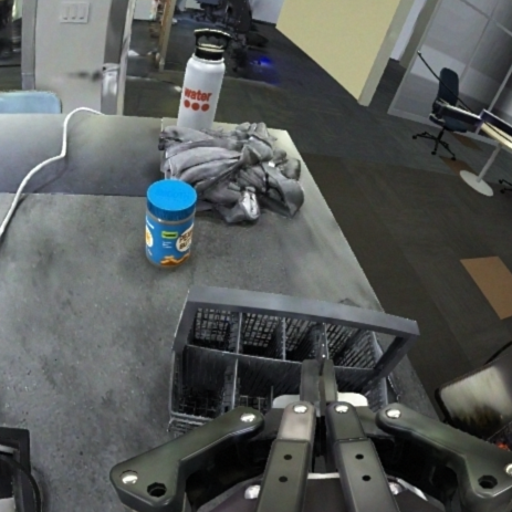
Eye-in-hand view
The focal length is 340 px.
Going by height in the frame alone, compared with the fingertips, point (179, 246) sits higher.
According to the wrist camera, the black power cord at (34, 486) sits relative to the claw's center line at 0.207 metres down.
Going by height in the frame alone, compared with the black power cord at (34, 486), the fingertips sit higher.
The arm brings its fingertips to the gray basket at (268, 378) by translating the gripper 0.049 metres to the left, 0.120 metres down and 0.184 metres forward.
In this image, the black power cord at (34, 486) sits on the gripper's left.
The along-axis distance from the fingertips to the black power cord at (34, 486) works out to 0.020 metres.
